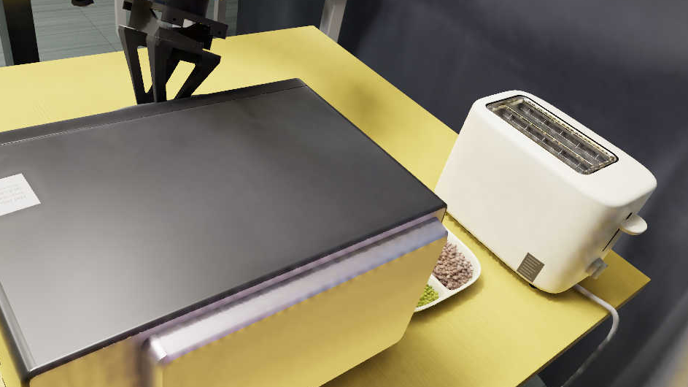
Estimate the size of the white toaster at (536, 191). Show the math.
Physical size ~ 22.7 cm
Opposite edges: (456, 138), (614, 243)
Size in pixels = sqrt((614 - 456)**2 + (243 - 138)**2) = 190 px
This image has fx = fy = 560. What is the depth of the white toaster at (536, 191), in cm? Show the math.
Distance = focal length * physical size / size in pixels = 560 * 22.7 / 190 = 66.9 cm
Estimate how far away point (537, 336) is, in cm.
65.6
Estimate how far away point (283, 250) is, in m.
0.398
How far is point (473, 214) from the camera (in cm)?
73.9
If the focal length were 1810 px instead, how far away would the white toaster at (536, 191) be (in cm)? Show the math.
Distance = focal length * physical size / size in pixels = 1810 * 22.7 / 190 = 216.2 cm
